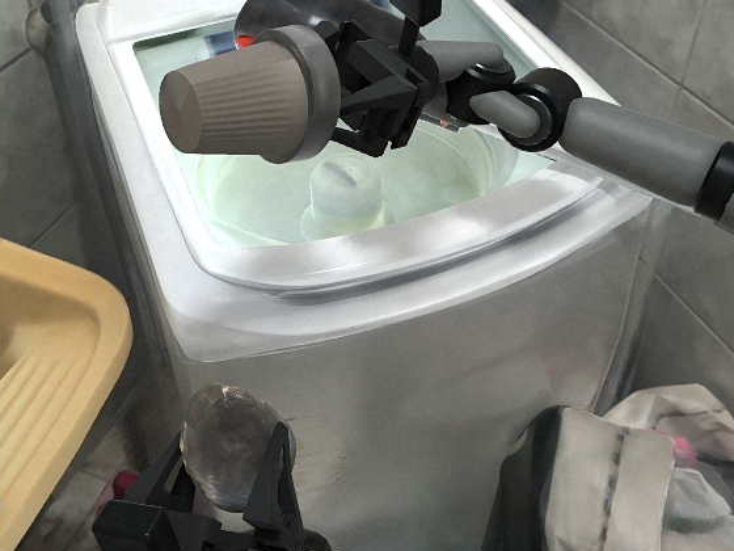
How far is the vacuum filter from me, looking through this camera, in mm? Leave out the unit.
528

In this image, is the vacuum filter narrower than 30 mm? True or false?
false

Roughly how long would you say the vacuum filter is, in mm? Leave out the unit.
129

